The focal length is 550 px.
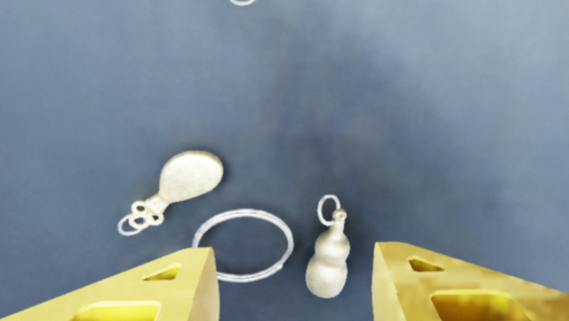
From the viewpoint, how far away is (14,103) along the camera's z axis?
0.126 metres

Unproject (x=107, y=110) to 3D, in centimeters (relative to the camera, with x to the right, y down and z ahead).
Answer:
(-4.1, -1.2, 12.8)

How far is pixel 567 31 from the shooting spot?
12.5 cm

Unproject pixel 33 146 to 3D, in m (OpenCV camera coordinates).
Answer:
(-0.060, -0.003, 0.132)

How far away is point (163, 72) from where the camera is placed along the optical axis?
124mm

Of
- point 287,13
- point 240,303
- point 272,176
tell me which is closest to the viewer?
point 287,13

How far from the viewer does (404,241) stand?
0.160 metres

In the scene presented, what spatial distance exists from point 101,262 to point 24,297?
2.8cm

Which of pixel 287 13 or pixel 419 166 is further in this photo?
pixel 419 166

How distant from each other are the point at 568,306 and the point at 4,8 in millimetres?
114

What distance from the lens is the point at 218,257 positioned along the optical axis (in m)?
0.158

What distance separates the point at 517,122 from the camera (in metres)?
0.139

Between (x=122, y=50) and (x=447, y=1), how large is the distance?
72 mm

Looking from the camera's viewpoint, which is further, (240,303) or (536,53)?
(240,303)

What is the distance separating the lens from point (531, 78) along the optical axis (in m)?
0.132

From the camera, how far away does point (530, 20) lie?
0.123 metres

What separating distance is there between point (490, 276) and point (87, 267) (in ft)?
0.385
